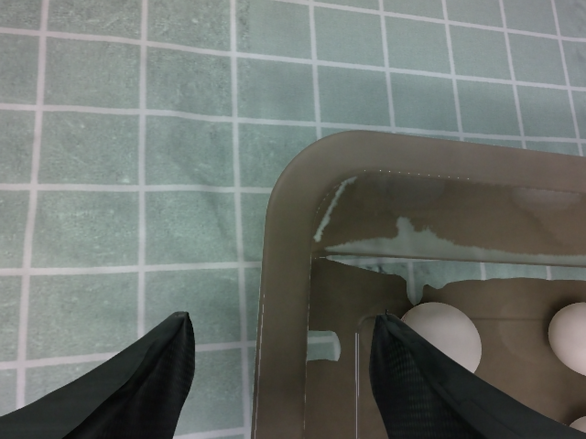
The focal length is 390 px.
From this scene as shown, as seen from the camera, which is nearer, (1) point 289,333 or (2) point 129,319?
(1) point 289,333

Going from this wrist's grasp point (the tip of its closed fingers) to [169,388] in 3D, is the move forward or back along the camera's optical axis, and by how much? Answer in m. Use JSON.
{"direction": "back", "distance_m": 0.024}

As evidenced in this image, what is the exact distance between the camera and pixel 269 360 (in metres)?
0.106

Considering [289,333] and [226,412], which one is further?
[226,412]

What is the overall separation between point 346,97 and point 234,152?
3.05 inches

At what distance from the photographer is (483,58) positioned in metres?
0.264

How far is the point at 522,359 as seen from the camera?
0.225 m

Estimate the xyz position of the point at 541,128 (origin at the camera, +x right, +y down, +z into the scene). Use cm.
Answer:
(17.1, -6.3, 26.5)

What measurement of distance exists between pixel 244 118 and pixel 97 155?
0.078 metres

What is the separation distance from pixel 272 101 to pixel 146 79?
0.068 m

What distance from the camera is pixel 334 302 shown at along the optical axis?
0.205m

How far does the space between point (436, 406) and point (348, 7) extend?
0.789 ft

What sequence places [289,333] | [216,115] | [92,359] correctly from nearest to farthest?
[289,333] → [92,359] → [216,115]

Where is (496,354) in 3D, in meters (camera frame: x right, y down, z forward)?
(0.117, 0.078, 0.222)

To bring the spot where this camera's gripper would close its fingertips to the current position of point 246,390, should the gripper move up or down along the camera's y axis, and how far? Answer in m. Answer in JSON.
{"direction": "down", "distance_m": 0.048}

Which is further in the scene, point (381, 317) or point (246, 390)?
point (246, 390)

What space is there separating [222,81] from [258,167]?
5.2 cm

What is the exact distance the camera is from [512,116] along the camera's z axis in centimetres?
26.1

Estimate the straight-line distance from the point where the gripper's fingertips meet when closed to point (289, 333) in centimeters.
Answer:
0.7

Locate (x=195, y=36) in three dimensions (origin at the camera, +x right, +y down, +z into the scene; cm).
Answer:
(-5.4, -10.2, 21.5)

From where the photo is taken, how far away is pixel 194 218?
0.644 ft

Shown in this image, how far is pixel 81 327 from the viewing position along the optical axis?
0.174 meters

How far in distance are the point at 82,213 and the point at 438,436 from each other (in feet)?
0.574

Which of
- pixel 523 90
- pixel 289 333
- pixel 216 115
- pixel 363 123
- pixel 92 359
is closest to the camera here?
pixel 289 333

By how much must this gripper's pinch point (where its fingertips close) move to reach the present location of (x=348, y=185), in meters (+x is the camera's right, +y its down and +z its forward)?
(0.020, -0.046, 0.014)

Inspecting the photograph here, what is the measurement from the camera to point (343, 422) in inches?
7.70

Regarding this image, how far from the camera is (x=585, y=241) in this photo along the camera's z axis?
0.201 meters
